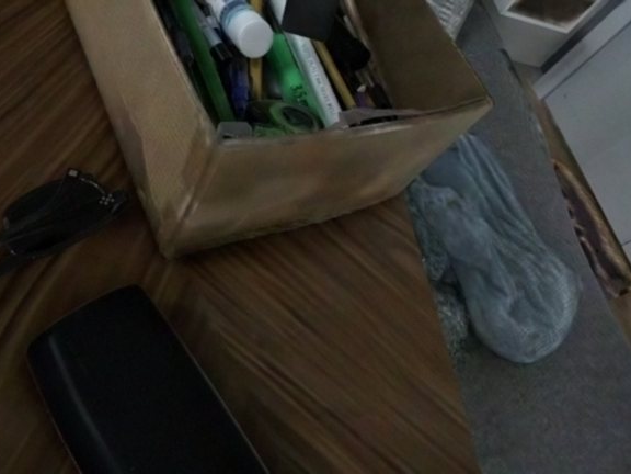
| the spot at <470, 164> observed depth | 106.7 cm |
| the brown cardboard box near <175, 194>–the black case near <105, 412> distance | 10.5 cm |
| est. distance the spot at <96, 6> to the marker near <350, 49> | 16.2 cm |
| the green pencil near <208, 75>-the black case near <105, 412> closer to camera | the black case |
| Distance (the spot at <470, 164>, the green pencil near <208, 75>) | 87.7 cm |
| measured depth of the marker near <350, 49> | 34.3 cm |
